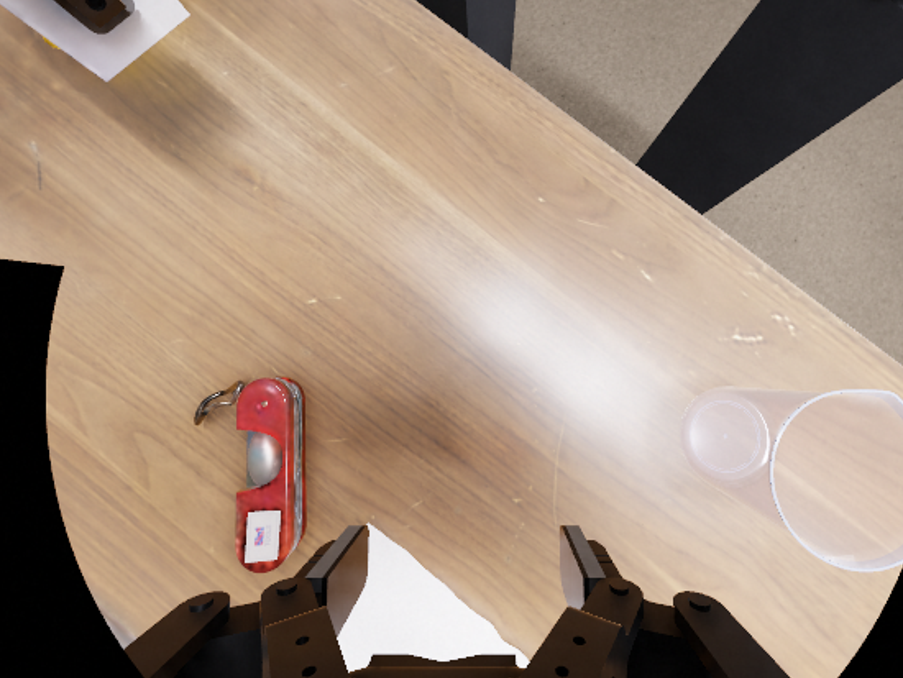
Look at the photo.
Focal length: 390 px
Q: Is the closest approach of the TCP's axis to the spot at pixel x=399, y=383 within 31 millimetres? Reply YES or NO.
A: NO.
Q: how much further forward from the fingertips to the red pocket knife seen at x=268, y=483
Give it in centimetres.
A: 8.6 centimetres.
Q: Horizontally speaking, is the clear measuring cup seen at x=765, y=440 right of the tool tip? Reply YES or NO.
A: YES.
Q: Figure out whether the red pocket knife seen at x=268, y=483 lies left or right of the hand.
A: Left.
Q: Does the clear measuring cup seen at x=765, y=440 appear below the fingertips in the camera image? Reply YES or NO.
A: NO.
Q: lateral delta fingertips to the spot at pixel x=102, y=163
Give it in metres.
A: Left: 0.272 metres.
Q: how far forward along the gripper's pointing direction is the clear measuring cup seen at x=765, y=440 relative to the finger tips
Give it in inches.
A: 1.1 inches.
